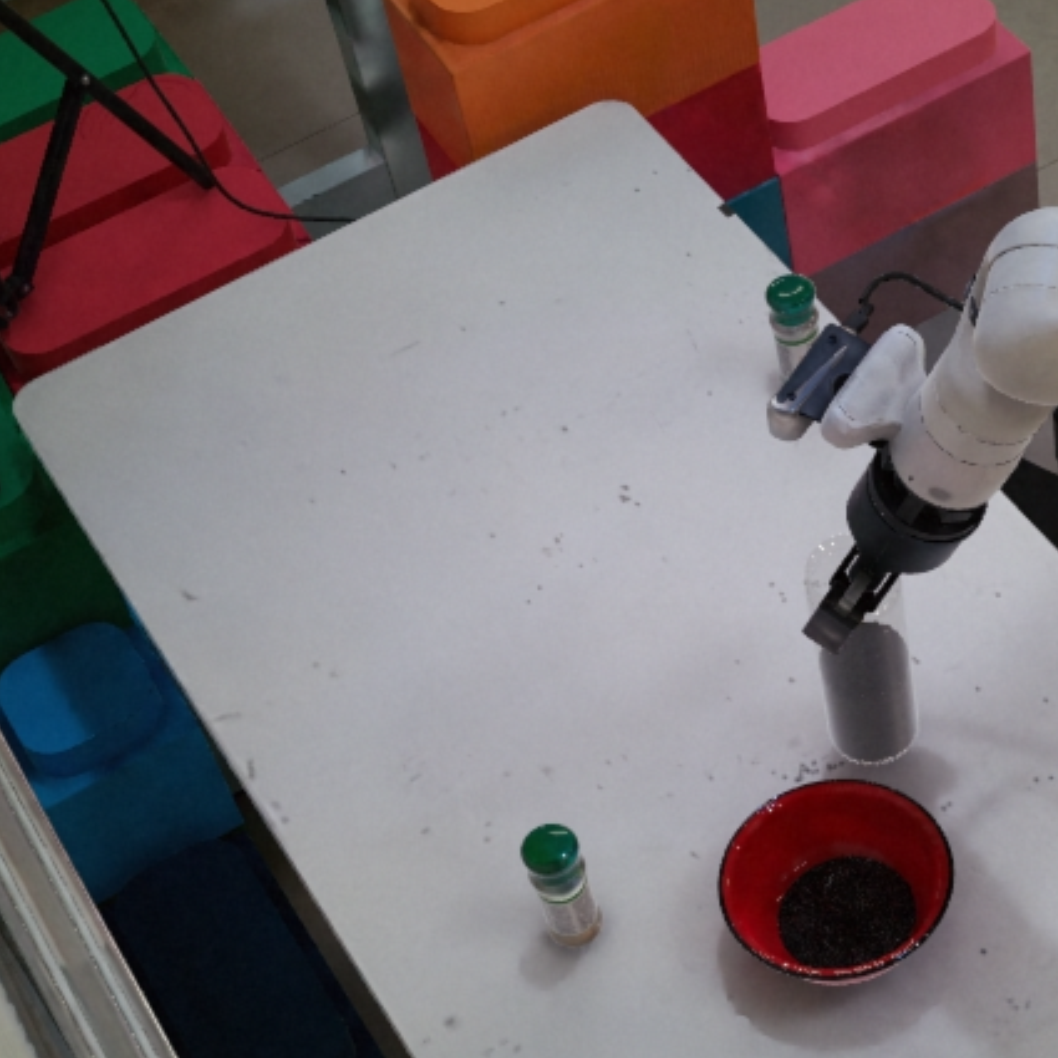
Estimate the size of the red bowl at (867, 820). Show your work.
Actual size ≈ 15.7 cm
Opposite edges: (756, 958), (915, 799)
Apparent size = sqrt((915 - 756)^2 + (958 - 799)^2) = 225 px
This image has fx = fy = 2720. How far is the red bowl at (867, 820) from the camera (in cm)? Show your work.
Distance from the camera = focal length * actual size / apparent size = 2720 * 15.7 / 225 = 189.8 cm
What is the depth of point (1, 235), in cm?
247.3
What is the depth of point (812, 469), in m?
2.111
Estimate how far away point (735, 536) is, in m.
2.077
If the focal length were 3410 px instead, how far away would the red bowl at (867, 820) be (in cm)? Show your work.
Distance from the camera = focal length * actual size / apparent size = 3410 * 15.7 / 225 = 237.9 cm
